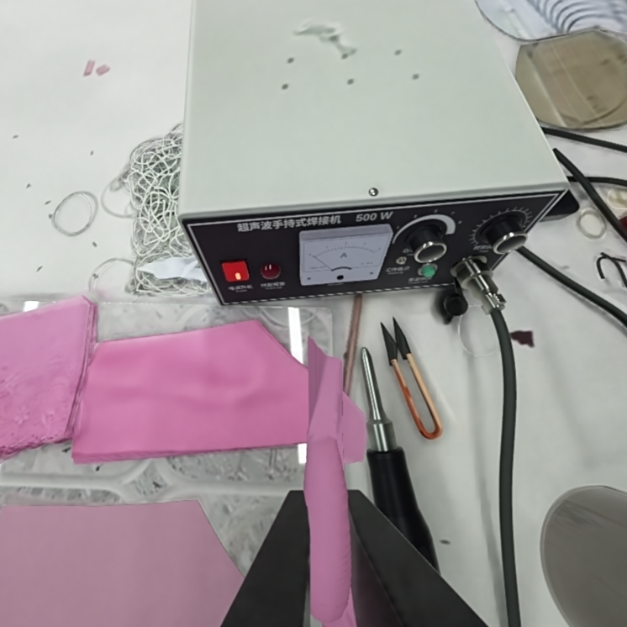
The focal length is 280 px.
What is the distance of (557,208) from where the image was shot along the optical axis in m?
0.30

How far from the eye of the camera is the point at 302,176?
7.04 inches

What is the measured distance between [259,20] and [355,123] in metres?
0.15

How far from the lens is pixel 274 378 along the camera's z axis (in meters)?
0.26

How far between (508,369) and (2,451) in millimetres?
399

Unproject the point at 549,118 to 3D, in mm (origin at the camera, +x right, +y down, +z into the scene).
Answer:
(296, -254, 356)

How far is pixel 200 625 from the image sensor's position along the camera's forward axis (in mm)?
224

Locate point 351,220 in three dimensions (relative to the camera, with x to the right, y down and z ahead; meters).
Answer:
(0.024, -0.066, 0.188)

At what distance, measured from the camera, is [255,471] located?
246mm

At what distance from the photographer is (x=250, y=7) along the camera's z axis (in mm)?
214

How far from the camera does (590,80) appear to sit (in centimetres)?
35.3

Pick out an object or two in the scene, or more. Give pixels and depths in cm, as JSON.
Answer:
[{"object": "ultrasonic machine", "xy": [333, 124], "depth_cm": 19.0}]

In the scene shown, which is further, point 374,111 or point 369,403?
point 369,403

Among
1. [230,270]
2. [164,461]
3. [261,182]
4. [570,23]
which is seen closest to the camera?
[261,182]

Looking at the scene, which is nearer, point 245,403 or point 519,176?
point 519,176

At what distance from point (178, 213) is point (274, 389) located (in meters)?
0.16

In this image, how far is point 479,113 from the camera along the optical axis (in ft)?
0.66

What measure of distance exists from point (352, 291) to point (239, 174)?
0.482ft
